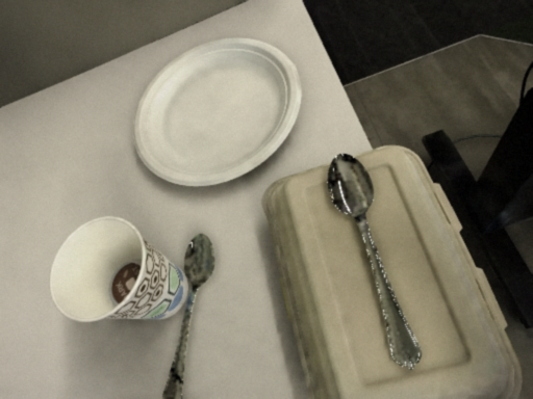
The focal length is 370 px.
object width the white plate:
22.3 cm.
the metal spoon @ (355, 195) distance from lens:
31.8 cm.
the paper cup depth estimate:
33.7 cm.
the paper cup real width:
11.0 cm.
viewer distance to the white plate:
51.0 cm.
dist the metal spoon @ (355, 195) to the white plate @ (188, 104):
29.4 cm.
